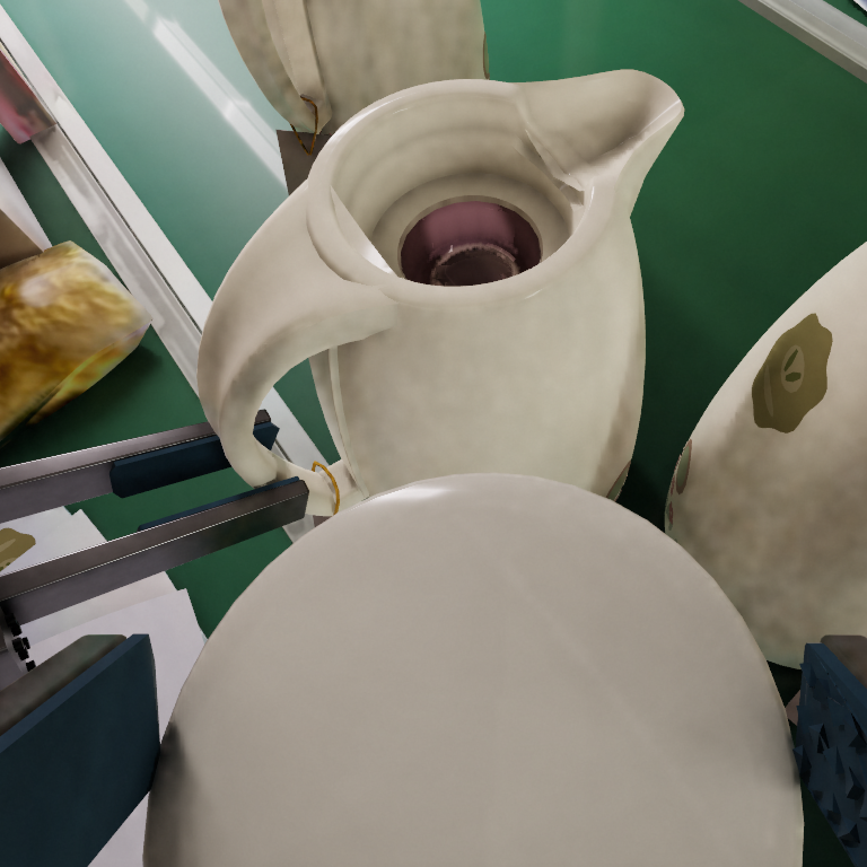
Relative to the gripper, the white pitcher at [414, 287] is on the left.
The forward offset of the white pitcher at [414, 287] from the gripper's fingertips along the approach axis is 97 millimeters.
